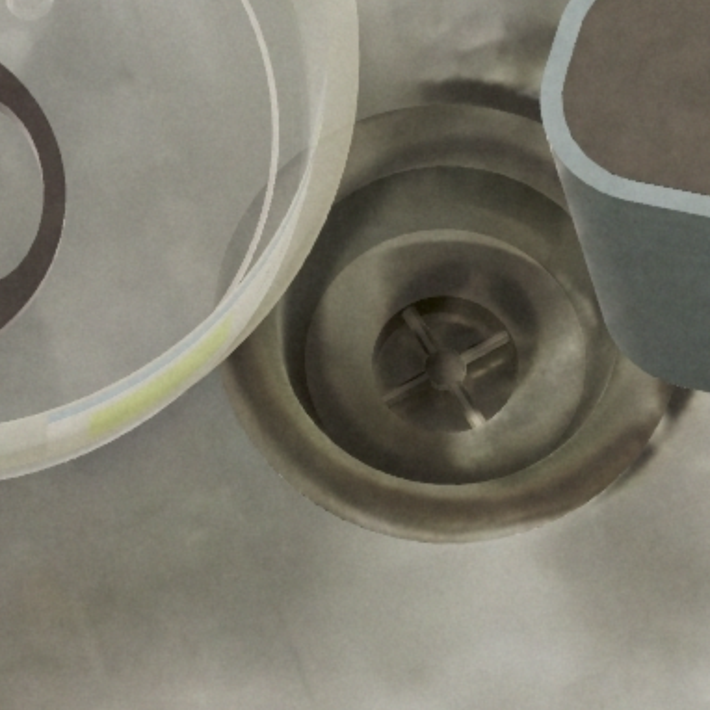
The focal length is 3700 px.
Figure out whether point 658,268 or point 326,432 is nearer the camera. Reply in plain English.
Pretty sure it's point 658,268.
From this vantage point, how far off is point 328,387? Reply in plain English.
The depth is 0.991 metres.
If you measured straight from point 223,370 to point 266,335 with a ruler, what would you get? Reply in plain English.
I'd say 0.015 metres.
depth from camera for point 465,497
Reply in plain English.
Its depth is about 0.948 metres.
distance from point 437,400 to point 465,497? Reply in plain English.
That's roughly 0.061 metres.
